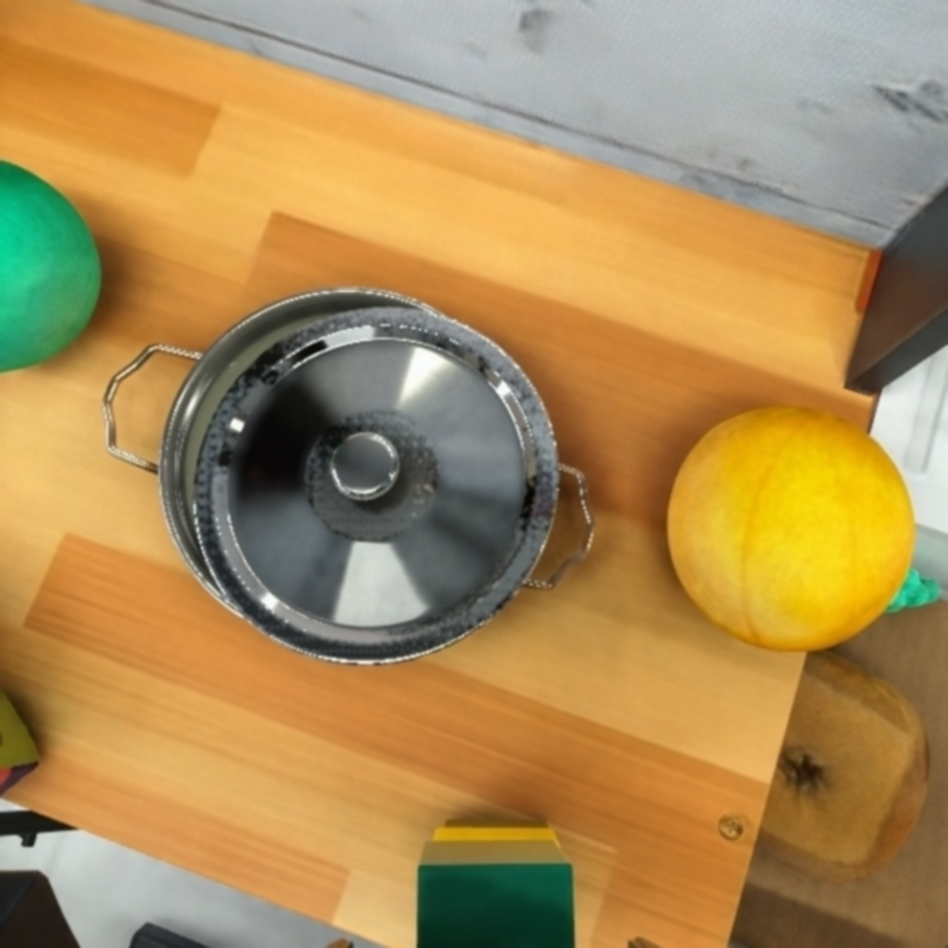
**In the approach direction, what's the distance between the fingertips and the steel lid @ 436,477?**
About 3.8 inches, forward only.

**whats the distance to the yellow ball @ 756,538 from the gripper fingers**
Looks like 4.3 inches.

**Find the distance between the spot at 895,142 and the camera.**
8.7 inches from the camera.

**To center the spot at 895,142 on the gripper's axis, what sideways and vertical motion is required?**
You'd move 4.4 inches to the right and 5.4 inches up.

